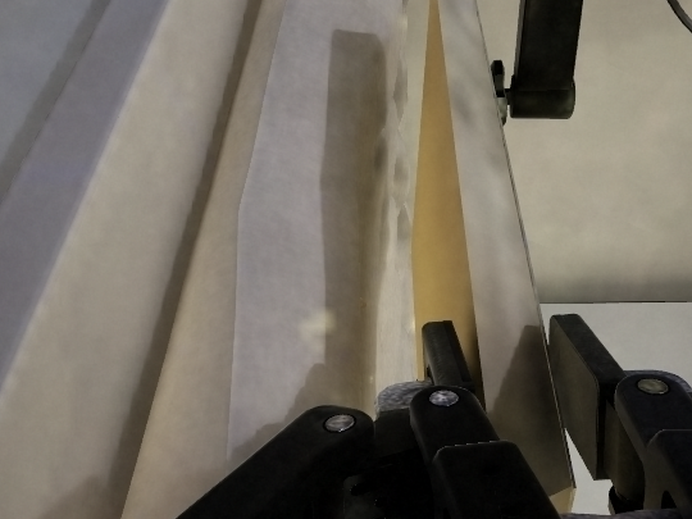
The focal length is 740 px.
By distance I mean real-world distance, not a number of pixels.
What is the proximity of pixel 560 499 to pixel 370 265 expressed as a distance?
0.207 metres

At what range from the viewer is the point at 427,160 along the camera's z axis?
0.928ft

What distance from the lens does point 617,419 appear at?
5.13 inches

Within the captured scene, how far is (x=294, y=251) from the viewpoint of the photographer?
21.6 centimetres

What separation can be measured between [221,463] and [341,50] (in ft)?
0.617

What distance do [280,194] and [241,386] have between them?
0.077 m

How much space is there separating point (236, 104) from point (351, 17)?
0.232 feet

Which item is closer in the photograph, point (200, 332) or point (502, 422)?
point (502, 422)

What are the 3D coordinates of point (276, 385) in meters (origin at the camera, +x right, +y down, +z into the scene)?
(-0.017, 0.030, 0.178)

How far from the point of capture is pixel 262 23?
0.990 ft

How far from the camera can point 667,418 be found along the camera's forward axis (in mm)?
115

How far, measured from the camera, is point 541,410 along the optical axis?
0.520 ft

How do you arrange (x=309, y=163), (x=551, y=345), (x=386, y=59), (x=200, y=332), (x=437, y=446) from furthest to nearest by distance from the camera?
(x=386, y=59) > (x=309, y=163) > (x=200, y=332) > (x=551, y=345) > (x=437, y=446)

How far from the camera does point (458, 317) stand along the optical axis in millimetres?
193

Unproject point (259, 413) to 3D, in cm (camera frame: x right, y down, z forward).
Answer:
(-2.0, 3.5, 16.9)

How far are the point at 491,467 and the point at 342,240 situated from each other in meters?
0.140

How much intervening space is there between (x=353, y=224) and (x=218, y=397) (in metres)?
0.089

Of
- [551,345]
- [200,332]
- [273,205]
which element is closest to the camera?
[551,345]

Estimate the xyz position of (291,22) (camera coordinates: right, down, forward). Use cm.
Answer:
(-2.1, -9.2, 29.0)

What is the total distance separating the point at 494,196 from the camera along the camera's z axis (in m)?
0.197

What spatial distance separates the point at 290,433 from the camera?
0.119 m

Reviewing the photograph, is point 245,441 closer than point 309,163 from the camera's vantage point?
Yes
